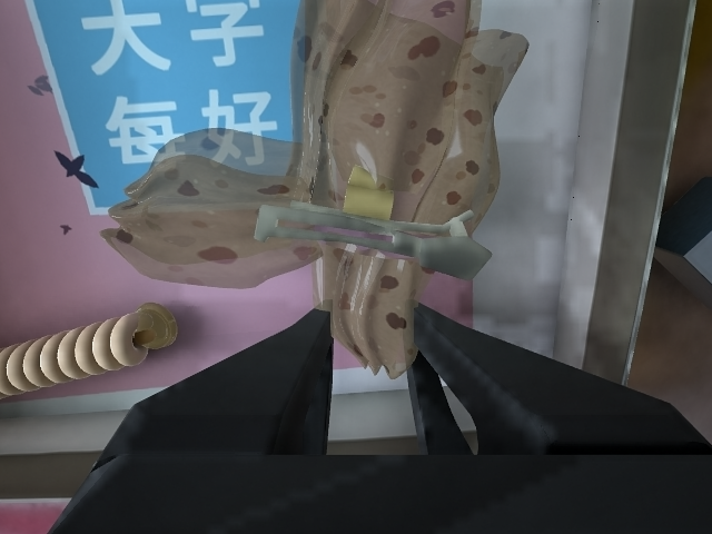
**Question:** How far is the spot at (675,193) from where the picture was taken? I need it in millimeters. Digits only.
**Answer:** 131

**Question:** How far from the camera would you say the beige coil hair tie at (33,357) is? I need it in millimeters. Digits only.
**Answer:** 121

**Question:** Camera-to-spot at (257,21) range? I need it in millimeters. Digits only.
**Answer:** 110

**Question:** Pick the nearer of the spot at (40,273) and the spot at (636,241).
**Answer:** spot at (636,241)

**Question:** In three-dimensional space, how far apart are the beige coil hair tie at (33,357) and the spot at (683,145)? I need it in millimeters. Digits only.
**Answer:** 227

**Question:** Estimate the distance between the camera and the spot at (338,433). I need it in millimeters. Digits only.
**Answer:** 134

